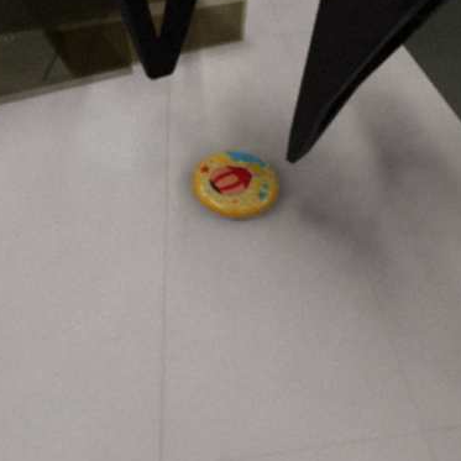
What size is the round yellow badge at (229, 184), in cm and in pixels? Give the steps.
Real size ≈ 4.3 cm
Endpoints: (191, 184), (278, 184)
Size in pixels = 278 - 191 = 87 px
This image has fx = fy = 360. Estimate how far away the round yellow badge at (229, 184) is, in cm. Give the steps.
Distance = focal length × real size / size in pixels = 360 × 4.3 / 87 = 17.8 cm
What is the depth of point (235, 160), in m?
0.186
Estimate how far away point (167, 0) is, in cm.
15.5
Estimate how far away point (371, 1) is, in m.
0.076
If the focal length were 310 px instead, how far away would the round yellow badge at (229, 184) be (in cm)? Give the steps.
Distance = focal length × real size / size in pixels = 310 × 4.3 / 87 = 15.3 cm
